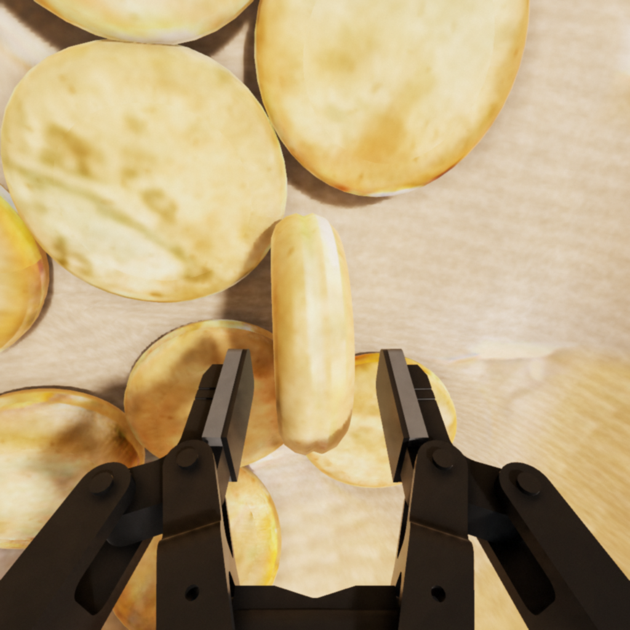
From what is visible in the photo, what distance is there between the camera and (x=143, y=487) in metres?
0.092

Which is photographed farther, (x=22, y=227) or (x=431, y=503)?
(x=22, y=227)

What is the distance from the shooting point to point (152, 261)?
5.85 inches

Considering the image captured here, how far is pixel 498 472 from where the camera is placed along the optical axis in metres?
0.095

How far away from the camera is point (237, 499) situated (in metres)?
0.224

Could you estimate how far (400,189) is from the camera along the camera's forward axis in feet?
0.493

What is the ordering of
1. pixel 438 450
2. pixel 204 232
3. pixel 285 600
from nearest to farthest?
pixel 285 600 → pixel 438 450 → pixel 204 232

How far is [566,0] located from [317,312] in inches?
5.70

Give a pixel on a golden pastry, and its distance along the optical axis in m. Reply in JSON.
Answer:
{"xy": [299, 365], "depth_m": 0.110}

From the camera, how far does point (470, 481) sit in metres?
0.093

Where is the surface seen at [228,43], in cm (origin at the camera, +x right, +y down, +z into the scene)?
(-3.1, -9.6, 13.3)

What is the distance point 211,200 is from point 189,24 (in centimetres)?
5.2

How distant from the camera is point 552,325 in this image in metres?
0.207

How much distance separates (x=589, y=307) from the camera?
194 millimetres

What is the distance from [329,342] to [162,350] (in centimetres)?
10.4

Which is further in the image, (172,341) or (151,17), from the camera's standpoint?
(172,341)

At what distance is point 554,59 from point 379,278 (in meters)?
0.112

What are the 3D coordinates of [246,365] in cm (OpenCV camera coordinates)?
(-2.3, 1.7, 12.4)
